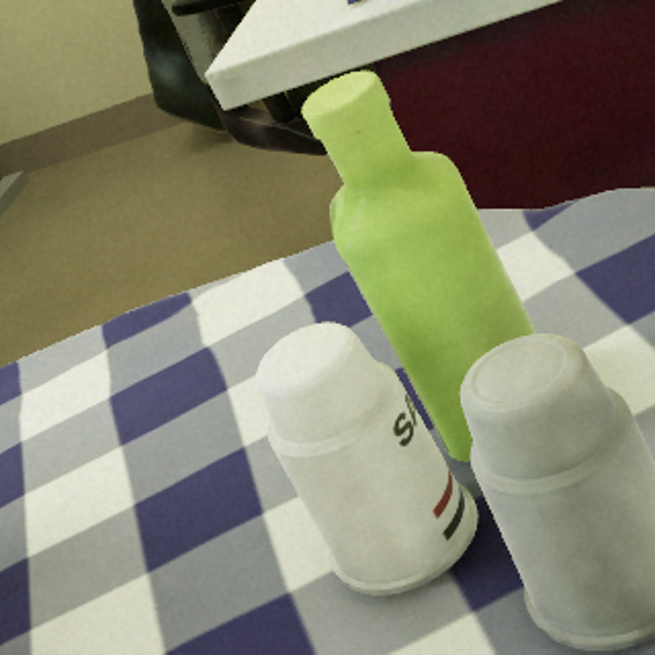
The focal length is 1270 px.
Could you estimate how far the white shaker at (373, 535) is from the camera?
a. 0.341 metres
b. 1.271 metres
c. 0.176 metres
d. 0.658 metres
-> a
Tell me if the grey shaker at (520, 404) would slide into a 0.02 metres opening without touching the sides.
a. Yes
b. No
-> b
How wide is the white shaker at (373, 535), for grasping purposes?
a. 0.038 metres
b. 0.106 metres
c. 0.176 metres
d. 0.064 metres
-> a
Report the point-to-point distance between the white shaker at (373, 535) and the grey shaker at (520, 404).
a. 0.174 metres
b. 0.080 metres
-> b
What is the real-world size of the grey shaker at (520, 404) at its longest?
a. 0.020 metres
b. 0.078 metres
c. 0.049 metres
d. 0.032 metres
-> b
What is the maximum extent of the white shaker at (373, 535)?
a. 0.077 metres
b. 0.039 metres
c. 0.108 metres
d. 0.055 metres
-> a
